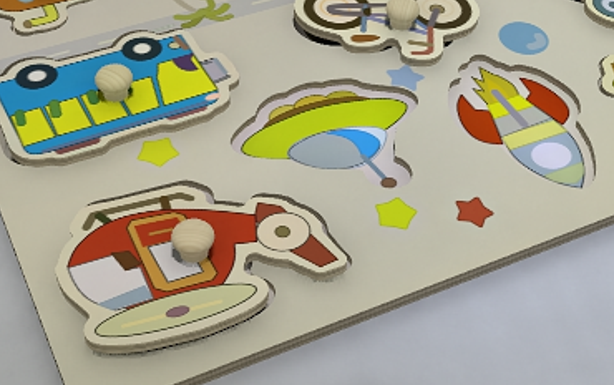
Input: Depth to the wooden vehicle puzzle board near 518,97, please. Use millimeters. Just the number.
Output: 369
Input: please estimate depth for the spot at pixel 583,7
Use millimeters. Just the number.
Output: 401
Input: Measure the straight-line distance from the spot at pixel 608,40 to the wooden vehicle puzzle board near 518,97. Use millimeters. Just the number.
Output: 49
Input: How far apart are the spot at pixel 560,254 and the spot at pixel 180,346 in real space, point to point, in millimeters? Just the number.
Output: 123
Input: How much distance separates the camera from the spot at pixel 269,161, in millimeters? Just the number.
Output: 338
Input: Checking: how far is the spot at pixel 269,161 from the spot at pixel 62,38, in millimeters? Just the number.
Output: 97
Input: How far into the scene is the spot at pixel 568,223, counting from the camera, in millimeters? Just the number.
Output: 326
